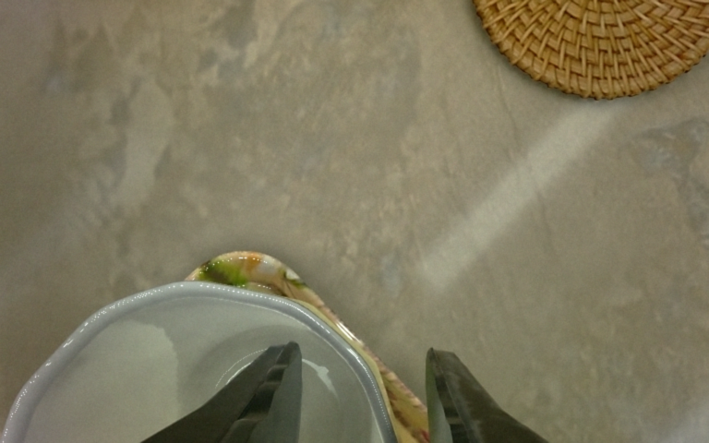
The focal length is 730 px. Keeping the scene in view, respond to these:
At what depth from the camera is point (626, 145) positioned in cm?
27.0

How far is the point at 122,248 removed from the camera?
0.27 m

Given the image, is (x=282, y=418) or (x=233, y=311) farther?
(x=233, y=311)

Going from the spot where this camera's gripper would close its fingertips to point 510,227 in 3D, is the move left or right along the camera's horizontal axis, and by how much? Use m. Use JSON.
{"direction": "right", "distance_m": 0.056}

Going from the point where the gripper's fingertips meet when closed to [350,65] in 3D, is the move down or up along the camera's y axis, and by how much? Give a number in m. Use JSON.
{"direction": "up", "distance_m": 0.083}

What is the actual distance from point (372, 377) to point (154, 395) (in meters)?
0.10

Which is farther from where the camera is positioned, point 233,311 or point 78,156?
point 78,156

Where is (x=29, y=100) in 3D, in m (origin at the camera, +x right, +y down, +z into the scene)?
(-0.126, -0.047, 0.284)

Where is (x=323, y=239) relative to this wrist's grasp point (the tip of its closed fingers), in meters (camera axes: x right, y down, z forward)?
(-0.012, -0.016, 0.129)

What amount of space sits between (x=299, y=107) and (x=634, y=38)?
12.6 cm

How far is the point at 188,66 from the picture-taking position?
28.3cm

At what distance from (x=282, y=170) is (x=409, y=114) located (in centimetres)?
5.2

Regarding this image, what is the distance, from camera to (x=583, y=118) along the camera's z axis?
272 mm

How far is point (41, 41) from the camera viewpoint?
288 mm

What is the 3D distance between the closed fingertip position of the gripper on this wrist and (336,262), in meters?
0.13

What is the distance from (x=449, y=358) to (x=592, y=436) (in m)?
0.14

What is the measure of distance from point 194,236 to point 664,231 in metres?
0.17

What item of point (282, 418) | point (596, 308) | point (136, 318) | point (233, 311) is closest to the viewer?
point (282, 418)

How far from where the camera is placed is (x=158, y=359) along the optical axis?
0.21m

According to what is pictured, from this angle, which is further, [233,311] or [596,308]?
[596,308]

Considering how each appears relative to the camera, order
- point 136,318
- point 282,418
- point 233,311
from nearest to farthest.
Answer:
point 282,418 → point 136,318 → point 233,311

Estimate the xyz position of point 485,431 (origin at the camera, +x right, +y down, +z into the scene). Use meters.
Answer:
(0.017, 0.028, 0.096)

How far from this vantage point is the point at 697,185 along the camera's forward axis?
267mm

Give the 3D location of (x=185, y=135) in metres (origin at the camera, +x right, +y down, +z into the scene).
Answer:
(-0.065, -0.033, 0.279)

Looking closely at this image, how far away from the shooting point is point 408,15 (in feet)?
0.92

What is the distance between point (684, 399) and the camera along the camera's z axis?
0.841ft

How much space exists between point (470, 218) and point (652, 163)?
70mm
